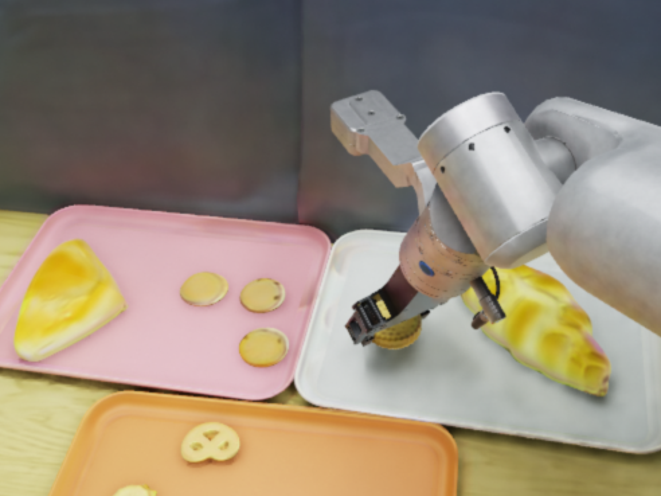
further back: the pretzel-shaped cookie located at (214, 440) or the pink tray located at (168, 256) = the pink tray
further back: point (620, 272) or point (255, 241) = point (255, 241)
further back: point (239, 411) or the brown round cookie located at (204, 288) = the brown round cookie located at (204, 288)
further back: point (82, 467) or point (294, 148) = point (294, 148)
